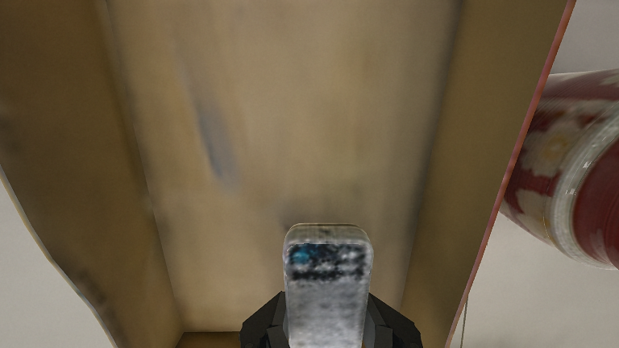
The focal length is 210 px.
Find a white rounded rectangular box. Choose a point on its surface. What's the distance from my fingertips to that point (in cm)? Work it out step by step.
Where the fingertips would meet: pixel (324, 308), depth ~ 15.4 cm
White rounded rectangular box: pixel (314, 274), depth ~ 12.1 cm
Forward = object depth - fingertip depth = 12.1 - 15.4 = -3.3 cm
Right of the fingertips ~ -0.8 cm
Down from the fingertips ~ -4.0 cm
Distance = sqrt(forward**2 + right**2 + down**2) = sqrt((-3.3)**2 + (-0.8)**2 + (-4.0)**2) = 5.2 cm
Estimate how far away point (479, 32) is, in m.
0.111
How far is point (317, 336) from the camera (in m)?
0.139
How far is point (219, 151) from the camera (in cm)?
15.5
